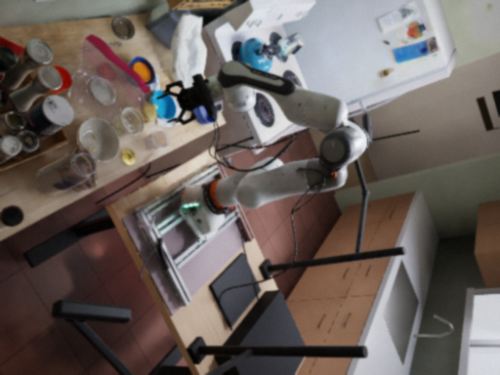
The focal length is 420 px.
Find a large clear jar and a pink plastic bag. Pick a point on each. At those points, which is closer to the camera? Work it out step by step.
Large clear jar: pixel (53, 178), depth ≈ 110.6 cm
Pink plastic bag: pixel (98, 62), depth ≈ 135.6 cm
Compare the depths: 110.6 < 135.6
Closer to the camera: large clear jar
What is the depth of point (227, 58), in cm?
204.4
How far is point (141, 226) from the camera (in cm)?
144.6
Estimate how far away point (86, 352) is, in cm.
209.2
